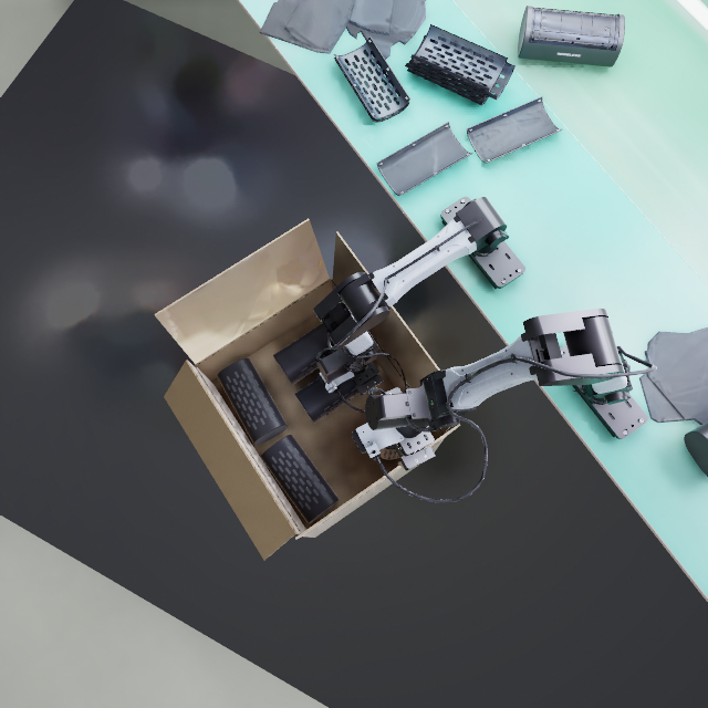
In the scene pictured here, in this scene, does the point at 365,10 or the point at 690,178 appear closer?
the point at 690,178

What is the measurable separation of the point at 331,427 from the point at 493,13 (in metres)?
1.058

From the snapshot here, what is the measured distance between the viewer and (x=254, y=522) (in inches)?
62.07

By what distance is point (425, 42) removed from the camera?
4.763 feet

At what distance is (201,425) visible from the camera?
1.619m

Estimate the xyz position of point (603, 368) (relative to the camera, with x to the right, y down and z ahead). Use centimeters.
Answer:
(32.7, 2.0, 88.9)

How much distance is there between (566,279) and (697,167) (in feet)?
1.252

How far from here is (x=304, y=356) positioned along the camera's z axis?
1.726 metres

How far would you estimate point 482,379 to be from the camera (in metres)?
0.979

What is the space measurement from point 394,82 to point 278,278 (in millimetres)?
504

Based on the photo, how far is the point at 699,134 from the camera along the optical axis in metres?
1.435

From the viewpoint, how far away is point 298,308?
1.749m

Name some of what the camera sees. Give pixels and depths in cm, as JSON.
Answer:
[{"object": "boxed speaker", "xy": [246, 403], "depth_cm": 170.4}, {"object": "dark curved shell", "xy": [402, 100], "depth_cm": 145.0}, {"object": "cardboard box", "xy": [208, 329], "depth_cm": 159.0}]

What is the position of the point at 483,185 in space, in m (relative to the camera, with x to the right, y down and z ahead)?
(0.271, -0.352, 1.414)

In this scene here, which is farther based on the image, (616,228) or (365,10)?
(365,10)

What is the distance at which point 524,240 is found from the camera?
4.523 feet

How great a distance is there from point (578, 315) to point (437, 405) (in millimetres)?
264
